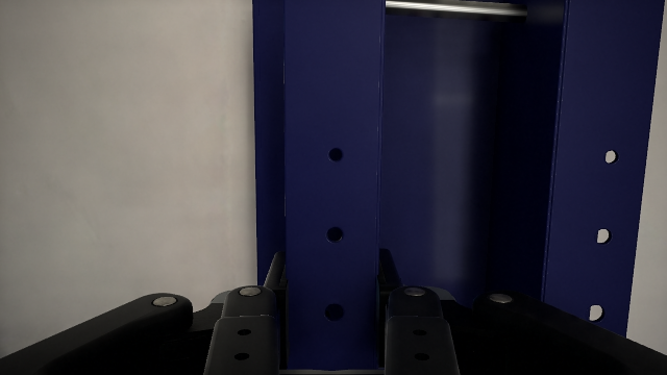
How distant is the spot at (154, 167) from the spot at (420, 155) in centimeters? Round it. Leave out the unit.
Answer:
11
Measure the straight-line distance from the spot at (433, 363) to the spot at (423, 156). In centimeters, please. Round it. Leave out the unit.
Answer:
11
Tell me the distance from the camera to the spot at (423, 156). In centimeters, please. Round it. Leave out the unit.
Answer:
19
